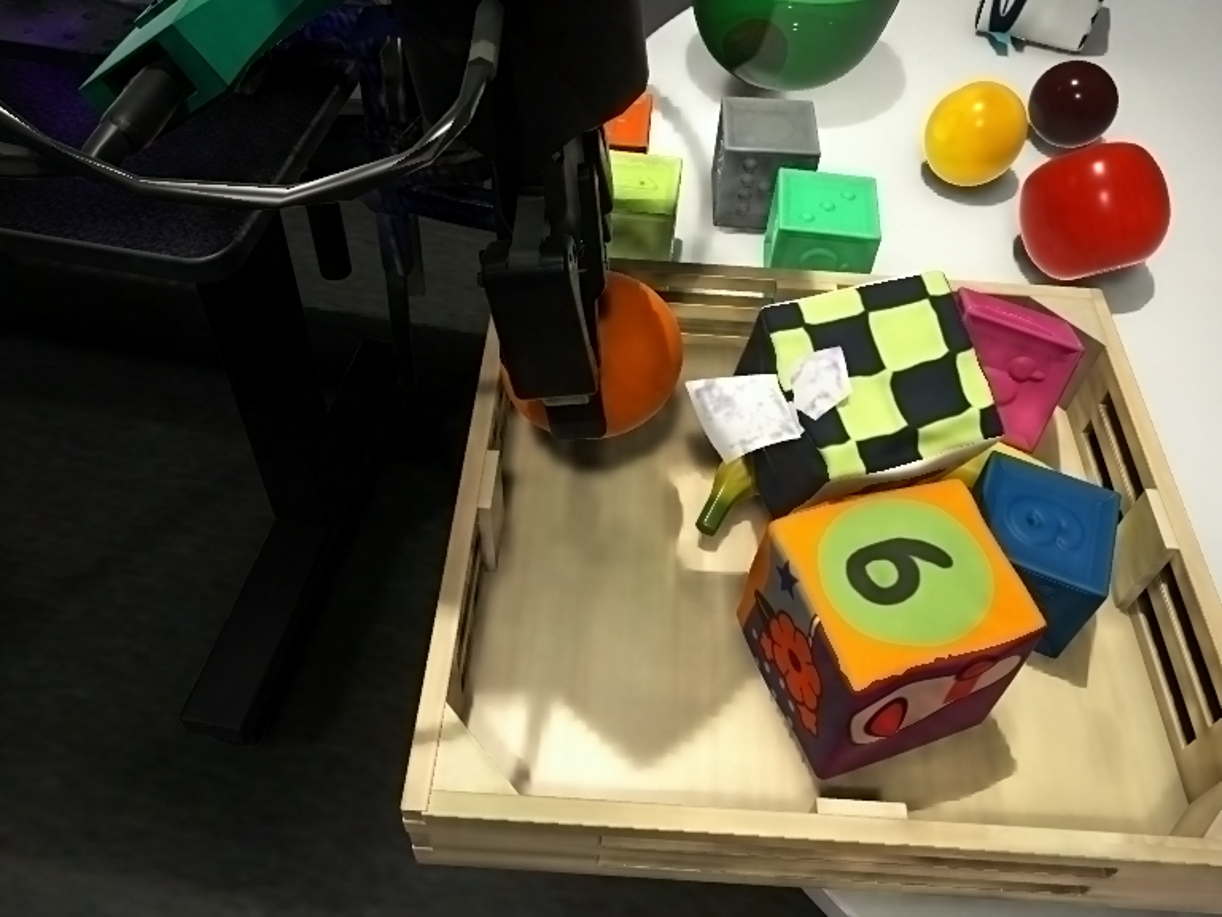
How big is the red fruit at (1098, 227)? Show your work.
Actual size ~ 6.7 cm
Opposite edges: (1079, 149), (1109, 270)
Size in pixels = sqrt((1109 - 1079)**2 + (270 - 149)**2) = 125 px
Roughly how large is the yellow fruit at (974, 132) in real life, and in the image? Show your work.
Actual size ~ 5.8 cm
Opposite edges: (954, 91), (996, 176)
Size in pixels = sqrt((996 - 954)**2 + (176 - 91)**2) = 95 px
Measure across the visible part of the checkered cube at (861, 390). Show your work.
Actual size ~ 10.8 cm
Opposite edges: (703, 428), (979, 363)
Size in pixels = sqrt((979 - 703)**2 + (428 - 363)**2) = 284 px
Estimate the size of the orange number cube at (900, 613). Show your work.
Actual size ~ 10.6 cm
Opposite edges: (757, 667), (1015, 570)
Size in pixels = sqrt((1015 - 757)**2 + (667 - 570)**2) = 276 px
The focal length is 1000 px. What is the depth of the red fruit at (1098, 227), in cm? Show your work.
Depth = focal length * actual size / size in pixels = 1000 * 6.7 / 125 = 53.6 cm
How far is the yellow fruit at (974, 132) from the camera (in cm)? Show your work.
Depth = focal length * actual size / size in pixels = 1000 * 5.8 / 95 = 61.1 cm
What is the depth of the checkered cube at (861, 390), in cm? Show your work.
Depth = focal length * actual size / size in pixels = 1000 * 10.8 / 284 = 38.0 cm
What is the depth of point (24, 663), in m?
1.20
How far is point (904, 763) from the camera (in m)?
0.39
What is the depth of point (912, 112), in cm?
69.2
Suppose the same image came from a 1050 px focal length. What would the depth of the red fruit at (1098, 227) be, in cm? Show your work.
Depth = focal length * actual size / size in pixels = 1050 * 6.7 / 125 = 56.3 cm
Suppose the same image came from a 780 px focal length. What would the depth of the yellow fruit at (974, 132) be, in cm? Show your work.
Depth = focal length * actual size / size in pixels = 780 * 5.8 / 95 = 47.6 cm
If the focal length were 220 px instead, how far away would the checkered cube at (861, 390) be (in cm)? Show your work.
Depth = focal length * actual size / size in pixels = 220 * 10.8 / 284 = 8.4 cm
